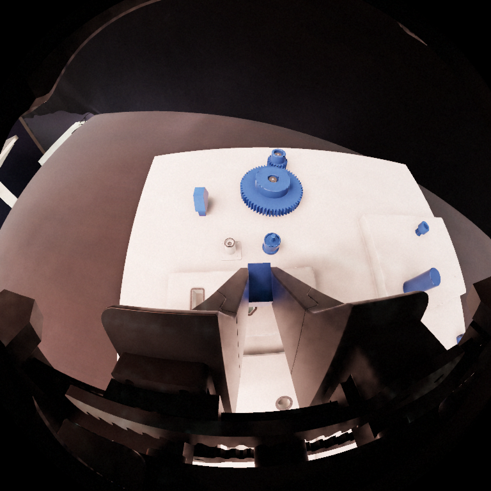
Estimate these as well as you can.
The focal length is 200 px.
What is the depth gap between the gripper fingertips and the small blue block at (202,196), along the approach direction only (cm)? Digits only.

7.2

vertical gripper-frame offset to the small blue block at (202,196) (cm)? Digits only. Positive means down.

-3.6

From the gripper's perspective, how far above or below its aim is the small blue stepped cylinder at (274,240) (cm)? Digits only. Positive means down.

-0.3

By how much, and which way, is the small blue block at (202,196) off to the side of the gripper (cm)? Digits only. Use signs: + is left.

4.1

Say the move that gets the fingers lined up with the small blue gear. [cm] Digits only. Use signs: + is left and down.

[-3.8, -7.0]

Quick one: is the small blue stepped cylinder at (274,240) leftward of the tool tip?

no

camera to the small blue stepped cylinder at (274,240) distance pls
[cm] Digits only.

15.9

